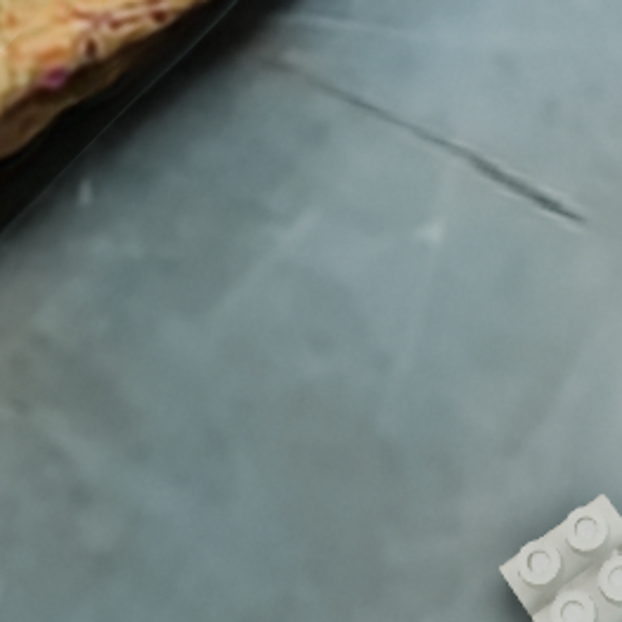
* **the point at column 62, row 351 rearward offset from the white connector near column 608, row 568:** 0.068 metres
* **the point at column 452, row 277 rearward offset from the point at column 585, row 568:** 0.041 metres
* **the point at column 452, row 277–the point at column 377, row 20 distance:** 0.071 metres
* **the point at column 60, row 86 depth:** 0.306 metres
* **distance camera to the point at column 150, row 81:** 0.322 metres
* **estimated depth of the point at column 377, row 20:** 0.321 metres
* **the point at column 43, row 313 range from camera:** 0.316 metres
